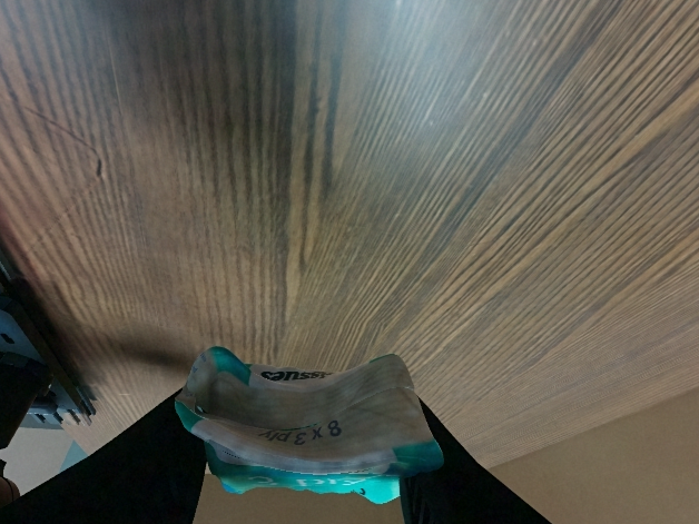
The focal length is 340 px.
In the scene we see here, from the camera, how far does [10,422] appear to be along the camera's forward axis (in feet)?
0.833

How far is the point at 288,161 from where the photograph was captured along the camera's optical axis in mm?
188

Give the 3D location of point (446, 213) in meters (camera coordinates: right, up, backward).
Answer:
(0.060, 0.032, -0.224)

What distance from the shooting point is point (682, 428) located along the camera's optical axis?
1.556 ft

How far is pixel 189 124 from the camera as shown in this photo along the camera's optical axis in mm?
168

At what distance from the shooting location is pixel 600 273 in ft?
0.919

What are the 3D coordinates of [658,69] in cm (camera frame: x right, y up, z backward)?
(14.2, 9.0, -16.8)

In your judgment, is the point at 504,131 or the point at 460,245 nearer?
the point at 504,131

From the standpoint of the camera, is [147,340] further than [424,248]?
Yes

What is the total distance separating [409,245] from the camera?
24.4cm

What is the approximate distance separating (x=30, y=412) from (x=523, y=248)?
480mm

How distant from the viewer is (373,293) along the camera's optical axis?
0.928 ft

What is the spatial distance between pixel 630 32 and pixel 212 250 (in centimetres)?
25.1

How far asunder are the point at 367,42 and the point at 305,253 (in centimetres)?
13.6

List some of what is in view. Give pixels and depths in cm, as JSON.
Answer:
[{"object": "small turquoise tissue pack", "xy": [323, 417], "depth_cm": 6.6}]

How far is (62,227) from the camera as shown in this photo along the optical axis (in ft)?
0.693

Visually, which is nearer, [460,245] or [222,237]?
[222,237]

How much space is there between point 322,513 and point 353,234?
774 mm
